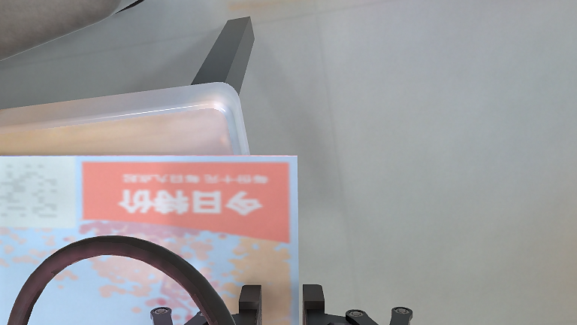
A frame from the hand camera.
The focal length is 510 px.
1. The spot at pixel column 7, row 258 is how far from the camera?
201 mm
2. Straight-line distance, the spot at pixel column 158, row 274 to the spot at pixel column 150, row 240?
16 mm
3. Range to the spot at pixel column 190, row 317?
215 mm
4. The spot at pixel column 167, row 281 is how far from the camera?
206 mm
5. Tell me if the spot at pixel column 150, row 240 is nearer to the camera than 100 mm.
nope
